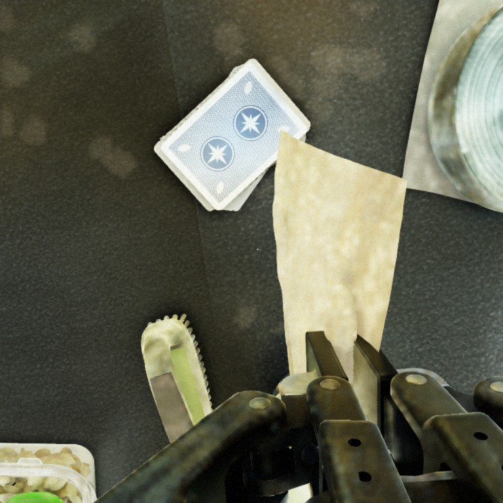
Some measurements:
Q1. Measure how far the clear plastic container at (66,459) is from the gripper's fingertips. Use inches.
A1. Approximately 11.8 in

Q2. wrist view, how much up or down to line the jaws with the scrub brush at (190,395)? Use inches.
A2. 4.6 in down

Q3. Does the scrub brush at (190,395) lie on the left-hand or right-hand side of the gripper?
A3. Left

